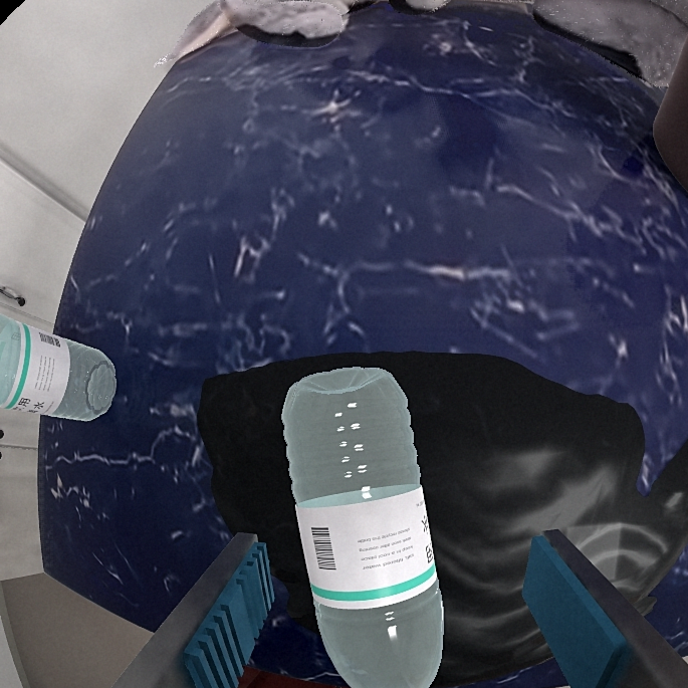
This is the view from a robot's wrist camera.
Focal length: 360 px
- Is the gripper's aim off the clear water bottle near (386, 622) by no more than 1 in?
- No.
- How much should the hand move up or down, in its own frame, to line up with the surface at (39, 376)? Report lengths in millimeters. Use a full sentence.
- For the arm to point straight at the surface at (39, 376), its up/down shift in the gripper's own frame is 51 mm up.
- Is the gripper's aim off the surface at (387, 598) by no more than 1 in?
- No.
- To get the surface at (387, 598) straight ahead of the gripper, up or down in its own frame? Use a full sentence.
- In gripper coordinates, pointing straight at the surface at (387, 598) requires the gripper to move down.
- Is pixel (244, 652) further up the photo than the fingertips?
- No.
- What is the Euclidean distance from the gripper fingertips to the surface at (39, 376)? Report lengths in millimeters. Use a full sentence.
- The separation between the fingertips and the surface at (39, 376) measures 261 mm.
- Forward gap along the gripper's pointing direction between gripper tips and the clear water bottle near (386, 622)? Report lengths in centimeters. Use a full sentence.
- Along where the gripper points, the separation between its tips and the clear water bottle near (386, 622) is 3.7 cm.
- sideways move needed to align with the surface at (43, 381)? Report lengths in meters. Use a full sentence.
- The lateral offset of the surface at (43, 381) from the gripper fingertips is 0.242 m to the left.
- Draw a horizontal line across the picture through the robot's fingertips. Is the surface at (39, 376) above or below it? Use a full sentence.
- The surface at (39, 376) appears above the robot's fingertips in the picture.
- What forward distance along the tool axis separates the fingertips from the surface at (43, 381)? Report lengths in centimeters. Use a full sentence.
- Moving straight along its axis, the tool tip reaches the level of the surface at (43, 381) after 8.8 cm.
